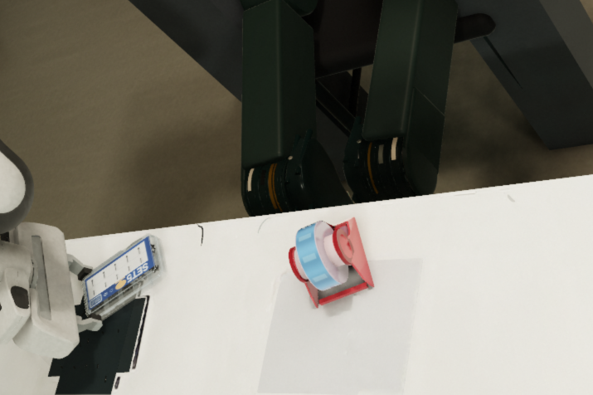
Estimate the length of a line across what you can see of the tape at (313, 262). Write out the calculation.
Physical size ≈ 9.3 cm
Edge pixels: (315, 222), (343, 296)
Apparent size = √((343 - 315)² + (296 - 222)²) = 79 px
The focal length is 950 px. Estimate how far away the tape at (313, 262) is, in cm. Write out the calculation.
Depth = focal length · physical size / apparent size = 950 · 9.3 / 79 = 111.8 cm
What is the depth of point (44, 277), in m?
1.249
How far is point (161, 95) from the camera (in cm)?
267.7
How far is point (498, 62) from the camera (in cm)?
164.6
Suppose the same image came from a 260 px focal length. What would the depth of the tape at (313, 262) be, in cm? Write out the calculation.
Depth = focal length · physical size / apparent size = 260 · 9.3 / 79 = 30.6 cm
